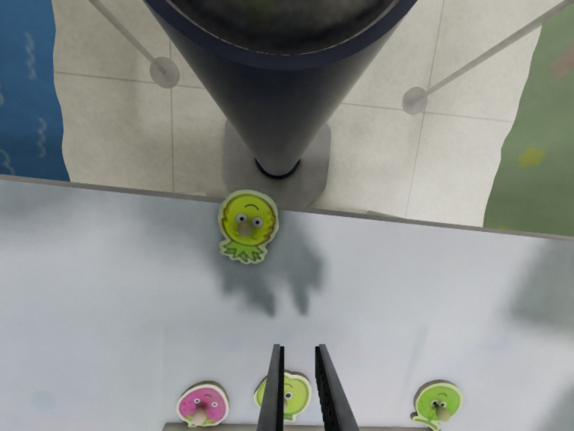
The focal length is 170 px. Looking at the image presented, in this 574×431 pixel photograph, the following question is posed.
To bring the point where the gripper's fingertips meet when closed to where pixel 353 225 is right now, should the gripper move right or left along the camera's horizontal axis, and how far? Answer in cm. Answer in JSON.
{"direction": "right", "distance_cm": 5.0}

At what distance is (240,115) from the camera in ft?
0.55

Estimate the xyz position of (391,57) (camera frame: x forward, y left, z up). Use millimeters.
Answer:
(811, -486, 737)

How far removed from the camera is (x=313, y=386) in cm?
17.7

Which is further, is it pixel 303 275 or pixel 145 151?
pixel 145 151

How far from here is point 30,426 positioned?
16.7 centimetres

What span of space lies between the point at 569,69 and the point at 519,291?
1.846 feet

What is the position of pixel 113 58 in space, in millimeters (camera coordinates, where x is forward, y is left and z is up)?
(753, 749, 678)

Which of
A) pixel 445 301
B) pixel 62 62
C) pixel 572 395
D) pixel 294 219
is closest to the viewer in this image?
pixel 294 219

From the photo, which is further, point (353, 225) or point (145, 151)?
point (145, 151)

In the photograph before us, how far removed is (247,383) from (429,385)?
0.615 ft

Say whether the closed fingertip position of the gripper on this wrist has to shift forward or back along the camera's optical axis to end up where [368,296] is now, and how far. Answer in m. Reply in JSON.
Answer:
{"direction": "forward", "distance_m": 0.045}

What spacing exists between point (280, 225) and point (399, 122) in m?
1.02

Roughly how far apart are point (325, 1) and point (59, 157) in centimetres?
62.9

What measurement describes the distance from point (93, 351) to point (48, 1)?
2.182 ft

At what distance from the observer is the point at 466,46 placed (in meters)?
0.82

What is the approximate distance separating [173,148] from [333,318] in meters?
0.97

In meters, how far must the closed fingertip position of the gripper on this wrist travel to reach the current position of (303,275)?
0.06

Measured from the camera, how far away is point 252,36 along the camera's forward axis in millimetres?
83

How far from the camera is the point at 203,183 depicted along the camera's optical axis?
852 millimetres

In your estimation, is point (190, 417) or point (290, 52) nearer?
point (290, 52)

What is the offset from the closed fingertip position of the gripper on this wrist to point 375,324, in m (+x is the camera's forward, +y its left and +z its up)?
(0.050, -0.078, -0.005)

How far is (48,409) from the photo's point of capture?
16.5 cm

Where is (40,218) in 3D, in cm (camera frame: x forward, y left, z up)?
(13.8, 19.6, -0.2)

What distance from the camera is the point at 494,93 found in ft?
2.83

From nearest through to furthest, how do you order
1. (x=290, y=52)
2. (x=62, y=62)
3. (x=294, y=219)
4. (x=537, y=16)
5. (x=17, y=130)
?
1. (x=290, y=52)
2. (x=294, y=219)
3. (x=17, y=130)
4. (x=62, y=62)
5. (x=537, y=16)

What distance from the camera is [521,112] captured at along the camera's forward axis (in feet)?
1.43
